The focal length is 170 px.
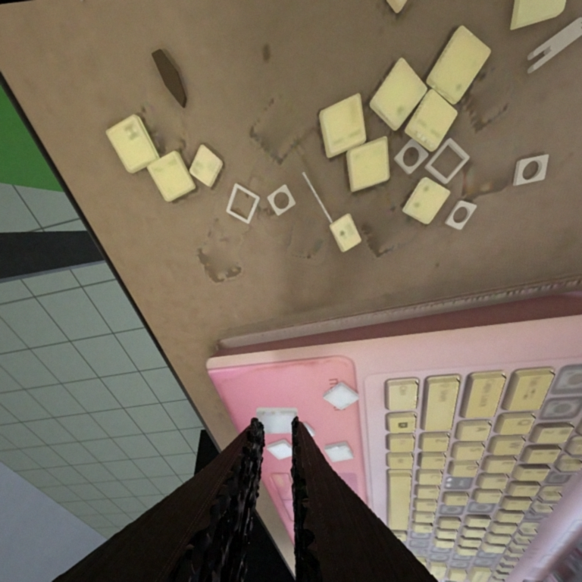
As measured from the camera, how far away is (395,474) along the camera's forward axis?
0.12 meters

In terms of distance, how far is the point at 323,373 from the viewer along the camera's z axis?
0.09m

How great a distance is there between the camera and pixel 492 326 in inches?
2.90

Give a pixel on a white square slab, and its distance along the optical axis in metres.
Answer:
(280, 422), 0.072 metres

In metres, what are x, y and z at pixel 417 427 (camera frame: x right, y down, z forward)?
(0.074, 0.081, 0.100)

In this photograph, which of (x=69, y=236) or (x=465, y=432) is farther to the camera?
(x=69, y=236)

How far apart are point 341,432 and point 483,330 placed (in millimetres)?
95

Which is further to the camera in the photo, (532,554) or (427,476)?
(532,554)

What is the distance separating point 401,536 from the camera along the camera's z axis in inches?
5.87

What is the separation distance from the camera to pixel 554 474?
0.347ft

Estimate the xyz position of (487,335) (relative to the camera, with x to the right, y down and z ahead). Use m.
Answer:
(0.087, 0.020, 0.075)

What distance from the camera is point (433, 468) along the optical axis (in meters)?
0.11

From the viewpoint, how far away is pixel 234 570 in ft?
0.14

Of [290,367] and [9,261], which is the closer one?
[290,367]

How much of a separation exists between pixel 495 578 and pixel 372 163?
0.39m

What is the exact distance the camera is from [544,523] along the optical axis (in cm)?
12.6

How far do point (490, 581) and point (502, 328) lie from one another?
12.42 inches

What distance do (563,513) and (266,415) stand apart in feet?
0.77
